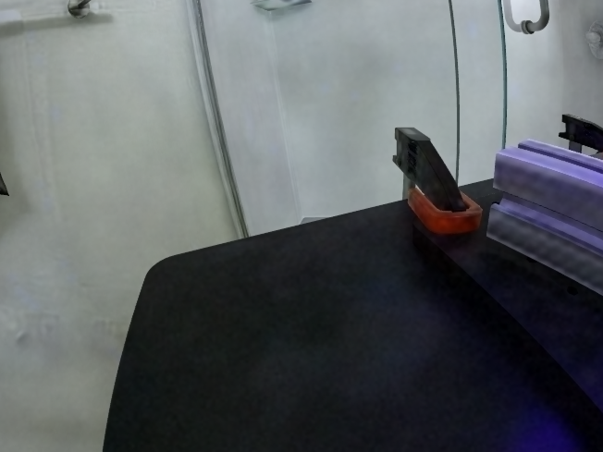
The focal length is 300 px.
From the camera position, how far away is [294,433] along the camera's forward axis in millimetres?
77

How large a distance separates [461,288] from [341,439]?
0.080 m

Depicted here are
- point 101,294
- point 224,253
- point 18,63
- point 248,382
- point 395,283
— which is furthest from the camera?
point 101,294

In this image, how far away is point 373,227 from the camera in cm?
17.6

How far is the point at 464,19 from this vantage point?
106.3cm

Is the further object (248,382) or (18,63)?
(18,63)

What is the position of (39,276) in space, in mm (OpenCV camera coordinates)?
(-461, 89, 385)

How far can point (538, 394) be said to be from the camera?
66 mm

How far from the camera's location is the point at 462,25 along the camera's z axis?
1081mm

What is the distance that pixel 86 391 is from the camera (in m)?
0.442

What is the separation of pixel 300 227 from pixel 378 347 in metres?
0.103

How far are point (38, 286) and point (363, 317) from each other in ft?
1.832

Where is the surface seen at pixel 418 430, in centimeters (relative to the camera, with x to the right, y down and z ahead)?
(3.4, 6.1, 7.0)

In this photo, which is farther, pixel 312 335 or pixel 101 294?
pixel 101 294

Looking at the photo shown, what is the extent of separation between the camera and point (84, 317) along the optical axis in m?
0.475

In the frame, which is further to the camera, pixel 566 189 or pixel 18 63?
pixel 18 63

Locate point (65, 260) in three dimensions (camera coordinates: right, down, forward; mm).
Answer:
(-443, 64, 443)

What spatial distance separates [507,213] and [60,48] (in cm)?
69.7

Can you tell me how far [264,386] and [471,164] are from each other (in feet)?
5.436

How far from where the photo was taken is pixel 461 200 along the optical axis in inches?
5.08

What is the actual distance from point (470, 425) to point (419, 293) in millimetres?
63

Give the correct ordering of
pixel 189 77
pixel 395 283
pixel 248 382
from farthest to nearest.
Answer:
pixel 189 77
pixel 395 283
pixel 248 382

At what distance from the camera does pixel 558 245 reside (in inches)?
3.37
